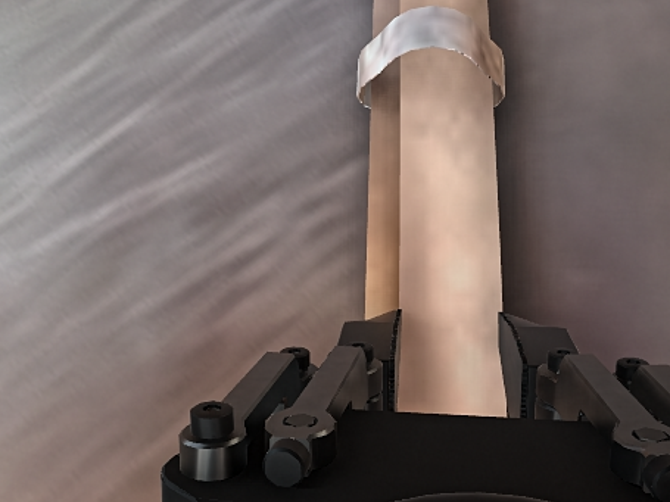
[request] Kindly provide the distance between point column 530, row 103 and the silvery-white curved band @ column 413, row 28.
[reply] Roughly 2.2 inches.
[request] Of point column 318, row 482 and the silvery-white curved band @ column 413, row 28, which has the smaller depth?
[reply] Point column 318, row 482.
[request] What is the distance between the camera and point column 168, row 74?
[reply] Roughly 11.2 inches.
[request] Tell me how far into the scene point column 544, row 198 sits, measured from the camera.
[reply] Roughly 10.3 inches.
